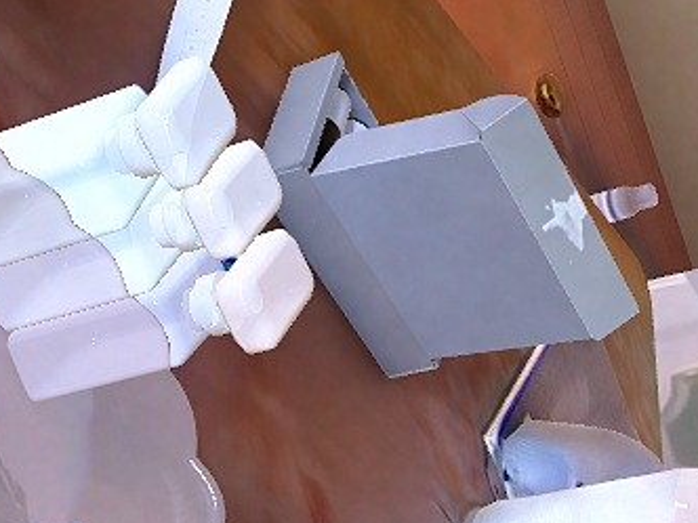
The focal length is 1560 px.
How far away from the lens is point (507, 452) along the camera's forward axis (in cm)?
80.1

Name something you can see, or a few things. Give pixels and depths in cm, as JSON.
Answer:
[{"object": "grey cardboard box", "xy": [486, 267], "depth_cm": 65.7}]

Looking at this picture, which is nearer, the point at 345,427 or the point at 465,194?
the point at 465,194

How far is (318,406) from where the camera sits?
66.3cm

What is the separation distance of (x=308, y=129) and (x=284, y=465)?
0.472 ft

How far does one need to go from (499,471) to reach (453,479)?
0.182ft

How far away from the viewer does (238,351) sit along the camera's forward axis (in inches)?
24.29

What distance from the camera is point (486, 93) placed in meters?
0.935

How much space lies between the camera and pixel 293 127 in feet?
2.207

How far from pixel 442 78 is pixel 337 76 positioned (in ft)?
0.632

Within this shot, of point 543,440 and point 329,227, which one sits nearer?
point 329,227

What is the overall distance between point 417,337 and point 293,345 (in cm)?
7.2

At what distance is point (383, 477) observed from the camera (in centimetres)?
70.0

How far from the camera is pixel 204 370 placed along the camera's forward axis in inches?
23.33

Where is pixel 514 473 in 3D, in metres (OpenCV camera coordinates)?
(0.085, 0.109, 0.795)

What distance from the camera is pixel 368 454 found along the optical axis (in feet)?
2.272

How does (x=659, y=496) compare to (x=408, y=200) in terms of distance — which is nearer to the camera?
(x=408, y=200)

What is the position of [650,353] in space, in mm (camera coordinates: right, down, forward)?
(215, 66, 1103)
